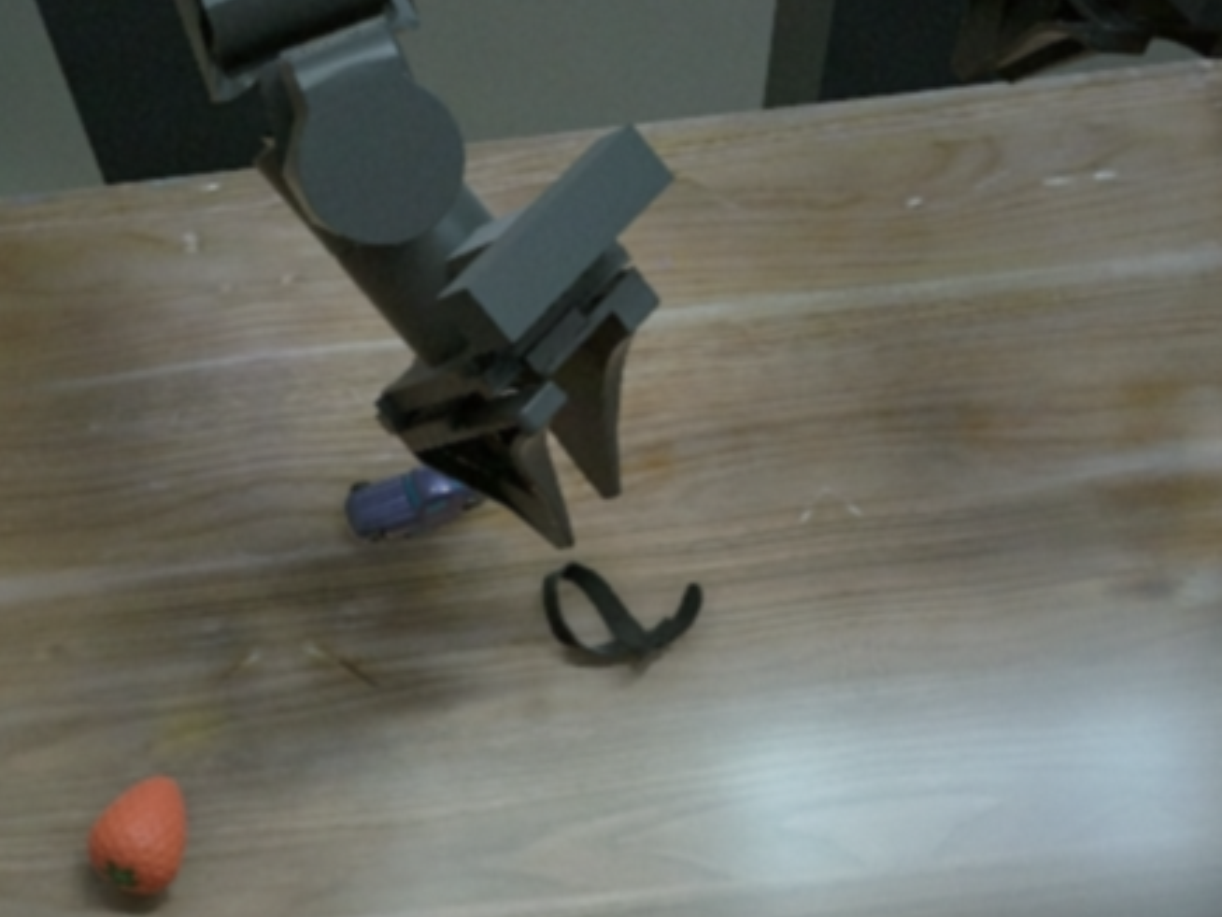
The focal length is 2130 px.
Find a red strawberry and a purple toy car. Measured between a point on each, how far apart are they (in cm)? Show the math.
Red strawberry: pixel (155, 825), depth ≈ 91.1 cm
Purple toy car: pixel (376, 506), depth ≈ 99.2 cm
Difference across the image ≈ 16.5 cm
Depth difference = 99.2 - 91.1 = 8.1 cm
Total distance = sqrt(difference across the image^2 + depth difference^2) = sqrt(16.5^2 + 8.1^2) = 18.4 cm
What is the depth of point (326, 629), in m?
0.982
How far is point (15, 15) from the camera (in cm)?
222.0
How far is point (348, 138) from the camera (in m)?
0.713
